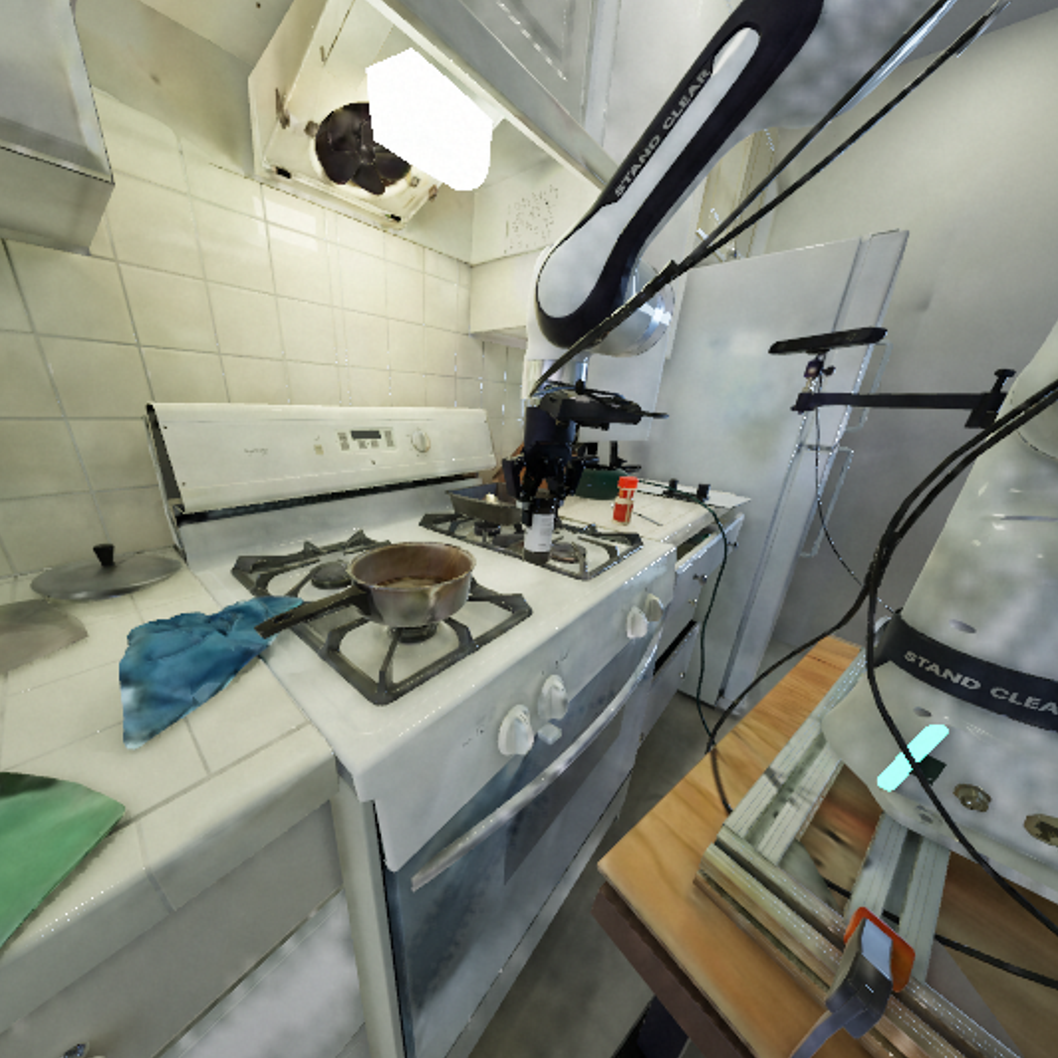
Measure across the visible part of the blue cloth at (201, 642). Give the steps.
True span: about 19.1 cm
Opposite edges: (121, 697), (272, 595)
Span in the image = sqrt((272 - 121)^2 + (697 - 595)^2) = 182 px
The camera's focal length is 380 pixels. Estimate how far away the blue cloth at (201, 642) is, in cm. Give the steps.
Depth = focal length * true span / span in the image = 380 * 19.1 / 182 = 39.9 cm
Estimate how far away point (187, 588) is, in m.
0.56
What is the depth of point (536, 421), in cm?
51.6
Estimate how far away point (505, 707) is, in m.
0.43
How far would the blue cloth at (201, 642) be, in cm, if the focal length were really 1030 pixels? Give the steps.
Depth = focal length * true span / span in the image = 1030 * 19.1 / 182 = 108.1 cm
